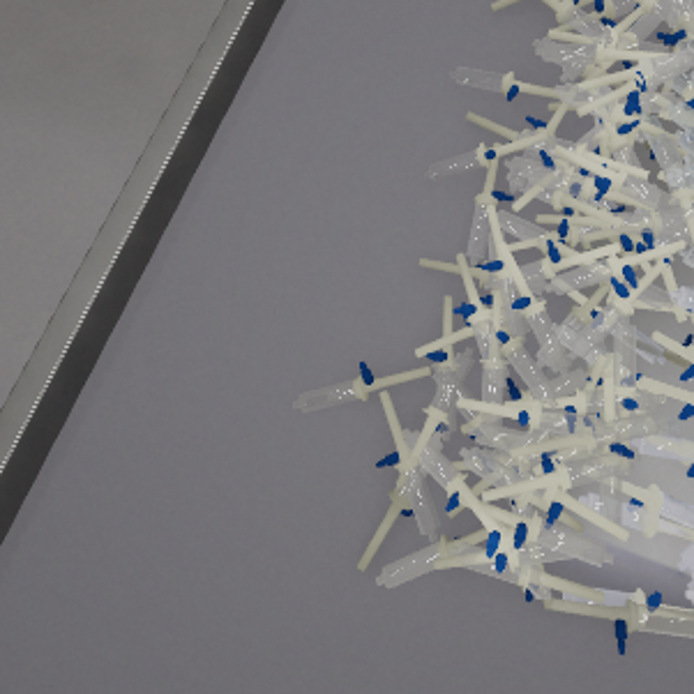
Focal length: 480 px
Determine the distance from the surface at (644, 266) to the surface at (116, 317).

39.9 centimeters

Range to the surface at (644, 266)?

30.2 centimeters

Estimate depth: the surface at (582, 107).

29.3 centimeters

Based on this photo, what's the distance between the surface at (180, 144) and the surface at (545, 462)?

35.3 centimeters

